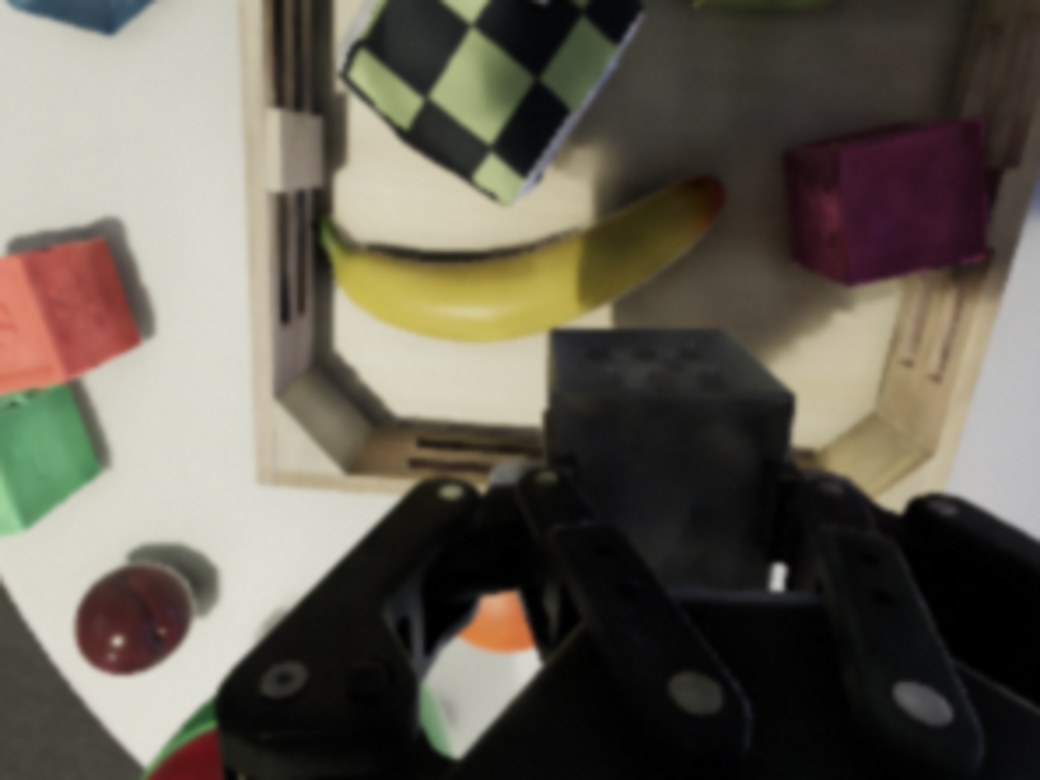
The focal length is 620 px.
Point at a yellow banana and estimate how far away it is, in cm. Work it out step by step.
Position in the image: (516, 309)
Opposite edges: (340, 285), (686, 249)
Apparent span = √((686 − 340)² + (285 − 249)²) = 348 px
Real span ≈ 14.9 cm
Distance = focal length × real span / apparent span = 620 × 14.9 / 348 = 26.5 cm
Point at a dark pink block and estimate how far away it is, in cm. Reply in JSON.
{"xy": [919, 208], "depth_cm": 23.5}
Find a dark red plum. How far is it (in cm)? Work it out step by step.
Position in the image: (141, 617)
Opposite edges: (95, 581), (171, 657)
Apparent span = √((171 − 95)² + (657 − 581)²) = 107 px
Real span ≈ 5.4 cm
Distance = focal length × real span / apparent span = 620 × 5.4 / 107 = 31.3 cm
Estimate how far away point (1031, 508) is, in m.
0.330
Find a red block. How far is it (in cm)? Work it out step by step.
Position in the image: (71, 309)
Opposite edges: (4, 255), (31, 387)
Apparent span = √((31 − 4)² + (387 − 255)²) = 135 px
Real span ≈ 5.4 cm
Distance = focal length × real span / apparent span = 620 × 5.4 / 135 = 24.8 cm
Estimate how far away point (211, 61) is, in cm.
26.9
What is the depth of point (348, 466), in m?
0.271
